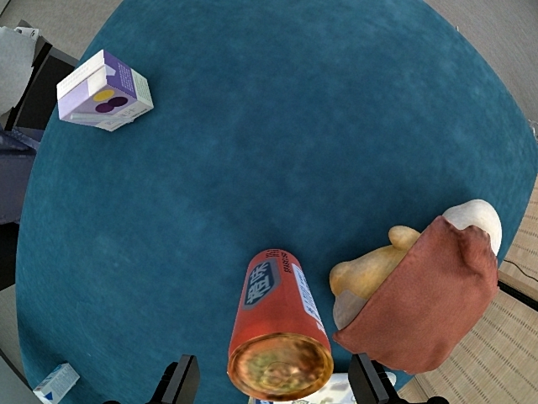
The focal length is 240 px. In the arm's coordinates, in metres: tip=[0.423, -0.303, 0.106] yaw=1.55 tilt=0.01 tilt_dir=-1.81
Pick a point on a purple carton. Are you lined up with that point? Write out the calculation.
Purple carton: at (84, 90)
Going straight down, the gripper lands at: (273, 276)
Offset right in the picture ≈ -0.161 m
Offset up in the picture ≈ 0.180 m
Picture right, in the arm's axes = (cos(yaw), sin(yaw)) = (cos(1.55), sin(1.55)) = (0.021, 1.000)
Picture up, in the arm's axes = (-sin(yaw), cos(yaw)) = (-1.000, 0.021)
Move = offset right · picture right + offset up · picture up = -0.161 · (0.021, 1.000) + 0.180 · (-1.000, 0.021) = (-0.183, -0.157) m
Goal = tip + move = (0.423, -0.303) + (-0.183, -0.157) = (0.240, -0.460) m
Length of the move = √((-0.183)² + (-0.157)²) = 0.241 m
Lined up (within 0.02 m)? 0.241 ≥ 0.02, so no
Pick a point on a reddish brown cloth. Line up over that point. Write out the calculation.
Reddish brown cloth: at (406, 332)
Going straight down, the gripper lands at: (273, 276)
Offset right in the picture ≈ 0.110 m
Offset up in the picture ≈ -0.022 m
Picture right, in the arm's axes = (cos(yaw), sin(yaw)) = (cos(1.55), sin(1.55)) = (0.021, 1.000)
Picture up, in the arm's axes = (-sin(yaw), cos(yaw)) = (-1.000, 0.021)
Move = offset right · picture right + offset up · picture up = 0.110 · (0.021, 1.000) + (-0.022) · (-1.000, 0.021) = (0.024, 0.110) m
Goal = tip + move = (0.423, -0.303) + (0.024, 0.110) = (0.447, -0.193) m
Length of the move = √(0.024² + 0.110²) = 0.113 m
Lined up to begin with (within 0.02 m)? 0.113 ≥ 0.02, so no
